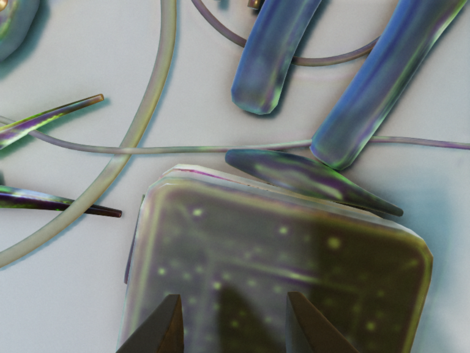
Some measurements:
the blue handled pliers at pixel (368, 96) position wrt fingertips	right by 1.7 inches, up by 1.2 inches, forward by 2.6 inches
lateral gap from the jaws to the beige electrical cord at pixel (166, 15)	left by 0.8 inches
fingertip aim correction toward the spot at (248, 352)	right by 0.2 inches, down by 1.6 inches
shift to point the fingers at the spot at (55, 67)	left by 2.4 inches, up by 1.5 inches
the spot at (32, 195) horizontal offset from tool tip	left by 2.7 inches
